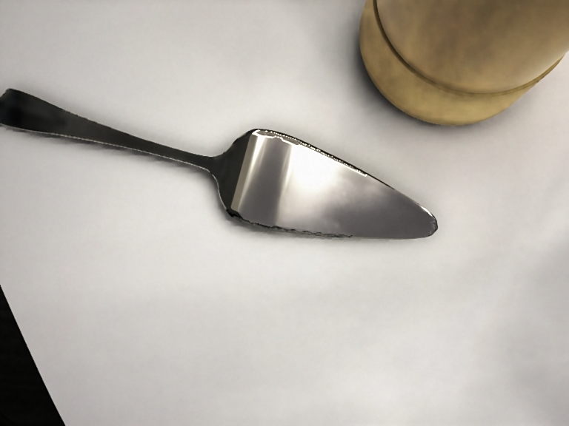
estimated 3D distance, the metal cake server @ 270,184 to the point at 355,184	42 mm
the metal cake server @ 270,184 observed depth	318 mm
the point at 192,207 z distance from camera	328 mm
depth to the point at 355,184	322 mm
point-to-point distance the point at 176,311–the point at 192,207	52 mm
